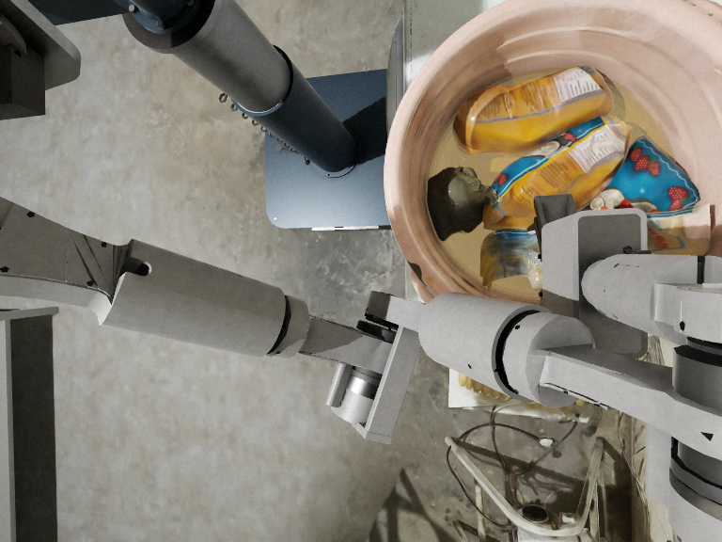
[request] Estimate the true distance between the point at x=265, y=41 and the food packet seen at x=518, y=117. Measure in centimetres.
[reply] 49.1
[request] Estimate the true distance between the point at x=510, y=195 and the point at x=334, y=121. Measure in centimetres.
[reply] 73.5
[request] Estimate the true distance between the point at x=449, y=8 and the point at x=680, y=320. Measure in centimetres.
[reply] 65.4
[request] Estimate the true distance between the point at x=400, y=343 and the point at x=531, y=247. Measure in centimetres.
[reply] 27.3
